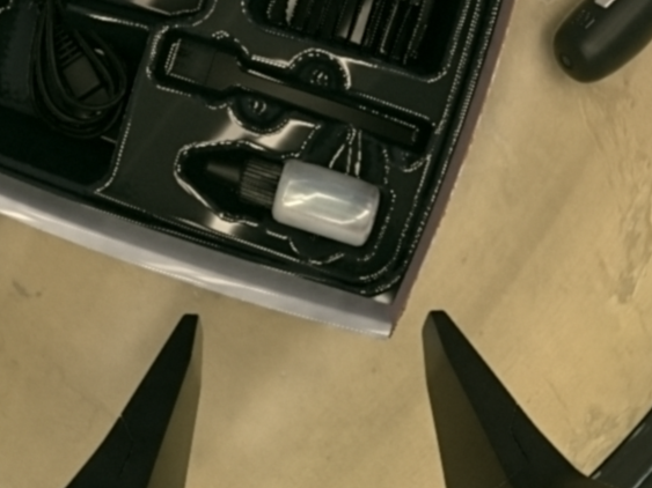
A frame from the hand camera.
left or right from the fingertips to the surface at (537, 407) = right
the small oil bottle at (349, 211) lateral position vs fingertips = 1.2 cm to the right
the small black cleaning brush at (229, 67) left/right of gripper = left
side shift to align with the black charging cable = 8.4 cm to the left
the surface at (317, 381) left-right offset relative to the gripper = 1.1 cm to the right
